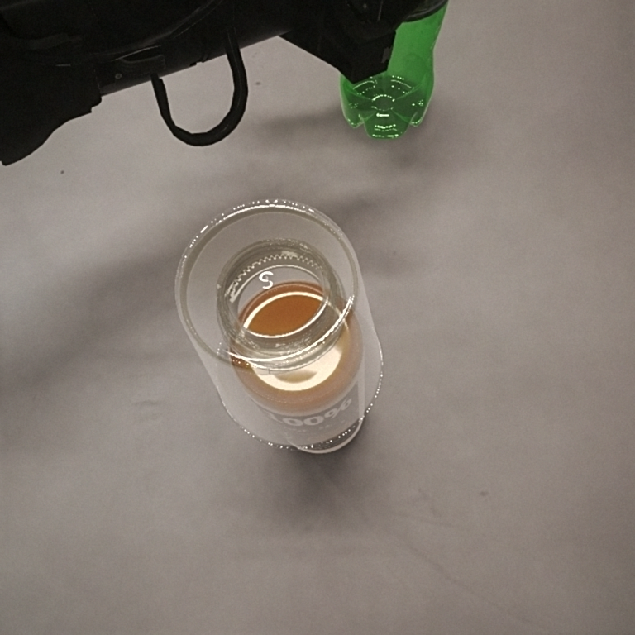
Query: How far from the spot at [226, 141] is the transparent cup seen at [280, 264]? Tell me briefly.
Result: Best guess: 27.2 cm.
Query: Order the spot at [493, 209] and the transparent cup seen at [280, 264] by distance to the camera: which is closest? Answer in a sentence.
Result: The closer one is the transparent cup seen at [280, 264].
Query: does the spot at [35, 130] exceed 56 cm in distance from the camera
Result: No.
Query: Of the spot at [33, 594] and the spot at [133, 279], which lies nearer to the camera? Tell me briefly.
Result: The spot at [33, 594], it seems.
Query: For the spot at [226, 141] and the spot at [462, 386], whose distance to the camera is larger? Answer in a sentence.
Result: The more distant is the spot at [226, 141].
